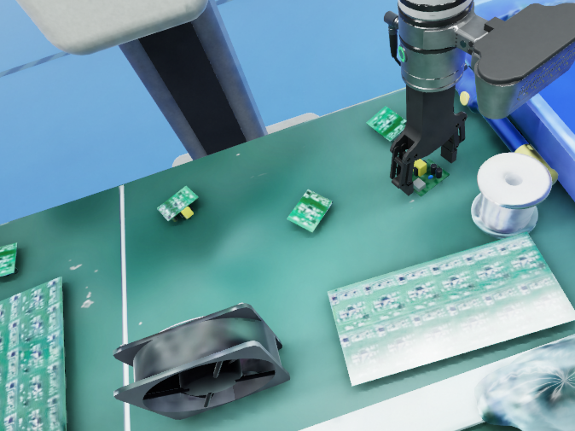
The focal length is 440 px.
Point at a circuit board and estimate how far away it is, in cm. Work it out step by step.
Position in the image: (386, 130)
Edge pixels: (379, 133), (394, 112)
Size in pixels = √((394 − 379)² + (133 − 112)²) = 26 px
Physical size ≈ 3.6 cm
Distance = focal length × physical size / size in pixels = 440 × 3.6 / 26 = 60.9 cm
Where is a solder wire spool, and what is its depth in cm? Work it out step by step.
Position in the image: (500, 195)
Edge pixels: (495, 238), (523, 153)
Size in pixels = √((523 − 495)² + (238 − 153)²) = 89 px
Physical size ≈ 9.4 cm
Distance = focal length × physical size / size in pixels = 440 × 9.4 / 89 = 46.5 cm
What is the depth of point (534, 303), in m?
0.420
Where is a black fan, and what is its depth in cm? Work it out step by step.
Position in the image: (194, 387)
Edge pixels: (113, 395), (277, 336)
Size in pixels = √((277 − 113)² + (395 − 336)²) = 174 px
Physical size ≈ 14.1 cm
Distance = focal length × physical size / size in pixels = 440 × 14.1 / 174 = 35.7 cm
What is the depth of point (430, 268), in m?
0.457
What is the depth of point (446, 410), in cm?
40.0
